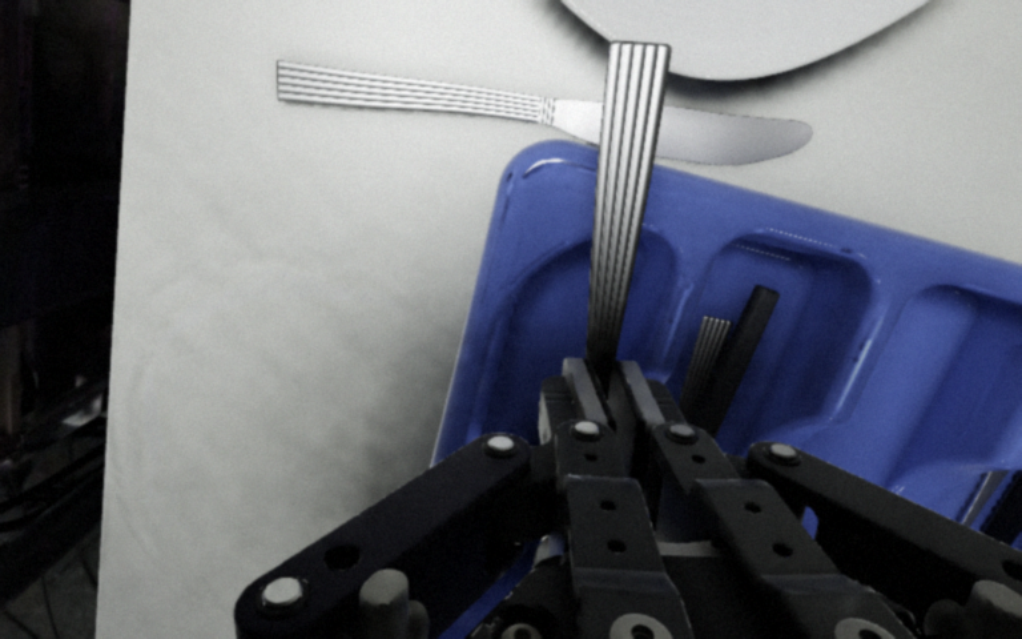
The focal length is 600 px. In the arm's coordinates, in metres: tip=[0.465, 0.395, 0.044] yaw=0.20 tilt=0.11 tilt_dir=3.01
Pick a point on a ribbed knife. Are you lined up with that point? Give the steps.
Ribbed knife: pixel (445, 97)
Spot straight below the gripper: (582, 298)
Error right in the image ≈ -0.061 m
Error up in the image ≈ 0.078 m
Image right, in the arm's axes = (cos(yaw), sin(yaw)) = (cos(0.20), sin(0.20)) = (0.980, 0.199)
Image up, in the arm's axes = (-sin(yaw), cos(yaw)) = (-0.199, 0.980)
Move = error right * image right + error up * image up = -0.061 * (0.980, 0.199) + 0.078 * (-0.199, 0.980) = (-0.075, 0.064) m
Target = tip + move = (0.465, 0.395) + (-0.075, 0.064) = (0.390, 0.459) m
Distance to move = sqrt((-0.075)^2 + 0.064^2) = 0.099 m
Lined up (within 0.02 m)? 0.099 >= 0.02, so no
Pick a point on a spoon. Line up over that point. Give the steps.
Spoon: pixel (720, 385)
Spot straight below the gripper: (582, 298)
Error right in the image ≈ 0.060 m
Error up in the image ≈ -0.032 m
Image right, in the arm's axes = (cos(yaw), sin(yaw)) = (cos(0.20), sin(0.20)) = (0.980, 0.199)
Image up, in the arm's axes = (-sin(yaw), cos(yaw)) = (-0.199, 0.980)
Move = error right * image right + error up * image up = 0.060 * (0.980, 0.199) + (-0.032) * (-0.199, 0.980) = (0.065, -0.019) m
Target = tip + move = (0.465, 0.395) + (0.065, -0.019) = (0.530, 0.376) m
Distance to move = sqrt(0.065^2 + (-0.019)^2) = 0.068 m
Lined up before the move (within 0.02 m)? 0.068 >= 0.02, so no
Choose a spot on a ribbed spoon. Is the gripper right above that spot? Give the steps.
Ribbed spoon: pixel (692, 394)
Spot straight below the gripper: (582, 298)
Error right in the image ≈ 0.052 m
Error up in the image ≈ -0.040 m
Image right, in the arm's axes = (cos(yaw), sin(yaw)) = (cos(0.20), sin(0.20)) = (0.980, 0.199)
Image up, in the arm's axes = (-sin(yaw), cos(yaw)) = (-0.199, 0.980)
Move = error right * image right + error up * image up = 0.052 * (0.980, 0.199) + (-0.040) * (-0.199, 0.980) = (0.059, -0.029) m
Target = tip + move = (0.465, 0.395) + (0.059, -0.029) = (0.524, 0.366) m
Distance to move = sqrt(0.059^2 + (-0.029)^2) = 0.066 m
Lined up (within 0.02 m)? 0.066 >= 0.02, so no
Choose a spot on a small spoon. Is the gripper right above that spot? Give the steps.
Small spoon: pixel (972, 511)
Spot straight below the gripper: (582, 298)
Error right in the image ≈ 0.181 m
Error up in the image ≈ -0.086 m
Image right, in the arm's axes = (cos(yaw), sin(yaw)) = (cos(0.20), sin(0.20)) = (0.980, 0.199)
Image up, in the arm's axes = (-sin(yaw), cos(yaw)) = (-0.199, 0.980)
Move = error right * image right + error up * image up = 0.181 * (0.980, 0.199) + (-0.086) * (-0.199, 0.980) = (0.194, -0.048) m
Target = tip + move = (0.465, 0.395) + (0.194, -0.048) = (0.659, 0.347) m
Distance to move = sqrt(0.194^2 + (-0.048)^2) = 0.200 m
Lined up (within 0.02 m)? 0.200 >= 0.02, so no
